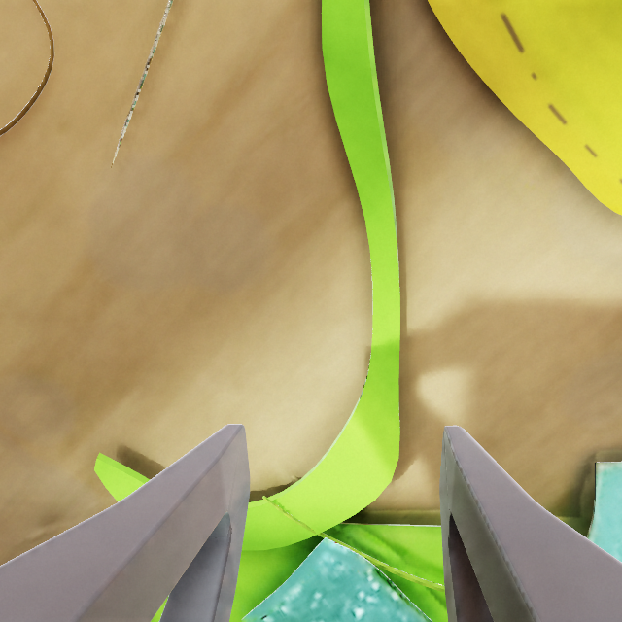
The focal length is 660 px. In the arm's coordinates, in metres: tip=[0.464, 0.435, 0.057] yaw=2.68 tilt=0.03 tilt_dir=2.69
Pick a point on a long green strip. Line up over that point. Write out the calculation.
Long green strip: at (369, 424)
Going straight down, the gripper lands at: (349, 342)
Error right in the image ≈ 0.005 m
Error up in the image ≈ -0.017 m
Image right, in the arm's axes = (cos(yaw), sin(yaw)) = (cos(2.68), sin(2.68)) = (-0.895, 0.445)
Image up, in the arm's axes = (-sin(yaw), cos(yaw)) = (-0.445, -0.895)
Move = error right * image right + error up * image up = 0.005 * (-0.895, 0.445) + (-0.017) * (-0.445, -0.895) = (0.003, 0.017) m
New position = tip + move = (0.464, 0.435) + (0.003, 0.017) = (0.467, 0.452) m
Length of the move = sqrt(0.003^2 + 0.017^2) = 0.017 m
Already lined up (within 0.02 m)? 0.017 < 0.02, so yes
